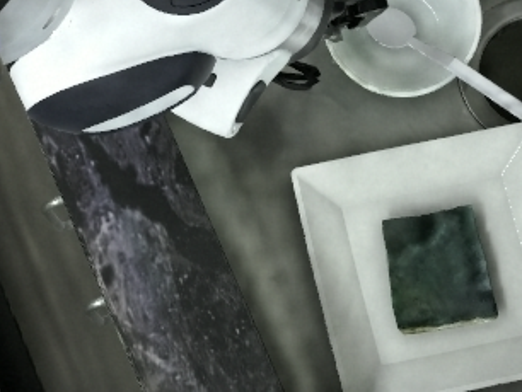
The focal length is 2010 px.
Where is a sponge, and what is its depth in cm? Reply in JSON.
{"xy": [444, 271], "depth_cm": 145.0}
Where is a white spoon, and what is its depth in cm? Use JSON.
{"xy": [400, 24], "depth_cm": 150.8}
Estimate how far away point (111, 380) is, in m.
2.184
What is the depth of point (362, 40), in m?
1.514
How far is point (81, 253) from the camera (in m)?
2.216
